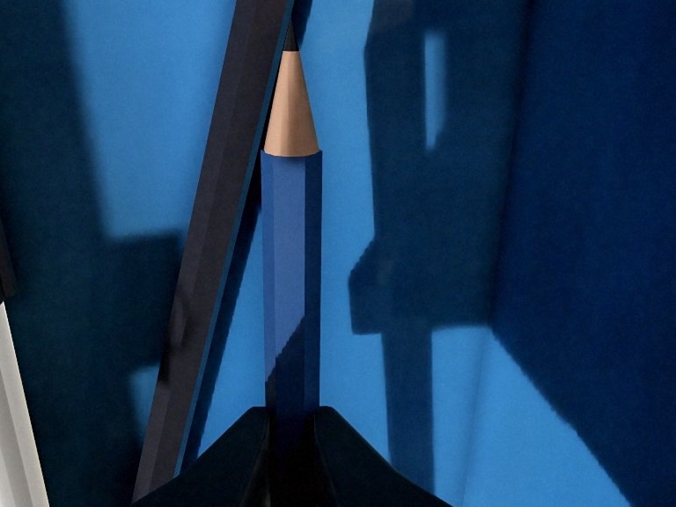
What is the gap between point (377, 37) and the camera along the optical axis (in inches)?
4.39

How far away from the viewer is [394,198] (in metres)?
0.13

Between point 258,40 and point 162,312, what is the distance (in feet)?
0.16

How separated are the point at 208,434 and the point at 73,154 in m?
0.06

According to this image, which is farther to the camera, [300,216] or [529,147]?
[529,147]

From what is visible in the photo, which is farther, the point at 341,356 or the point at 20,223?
the point at 341,356

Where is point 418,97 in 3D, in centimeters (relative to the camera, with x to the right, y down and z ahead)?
(1.3, -2.5, 11.8)

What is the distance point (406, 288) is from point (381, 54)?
4.4 cm

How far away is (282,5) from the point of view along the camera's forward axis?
0.10 metres

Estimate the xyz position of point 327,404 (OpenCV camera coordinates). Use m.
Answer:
(-0.002, 0.030, 0.146)

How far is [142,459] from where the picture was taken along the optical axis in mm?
134

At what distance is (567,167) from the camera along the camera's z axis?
11.6 centimetres

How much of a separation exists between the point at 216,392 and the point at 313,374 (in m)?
0.04

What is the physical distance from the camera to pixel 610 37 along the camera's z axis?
0.337ft

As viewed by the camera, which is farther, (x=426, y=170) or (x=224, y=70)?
(x=426, y=170)

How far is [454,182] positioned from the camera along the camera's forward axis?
0.421 feet

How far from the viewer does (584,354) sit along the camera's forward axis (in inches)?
4.79
